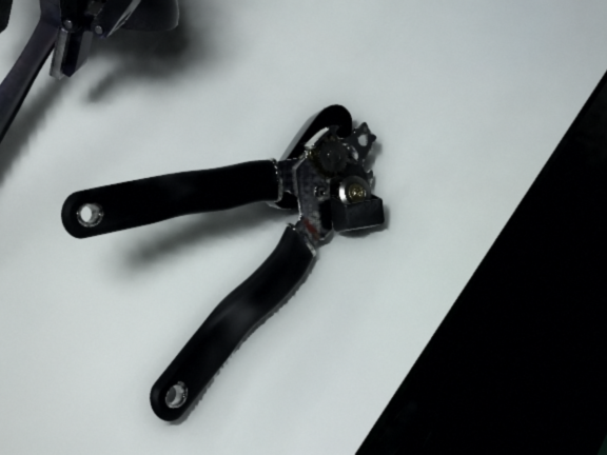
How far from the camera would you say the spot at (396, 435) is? 1.419 m
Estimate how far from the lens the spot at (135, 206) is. 0.771 m
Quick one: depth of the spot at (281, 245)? 0.819 m
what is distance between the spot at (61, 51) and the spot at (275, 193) 0.148 m
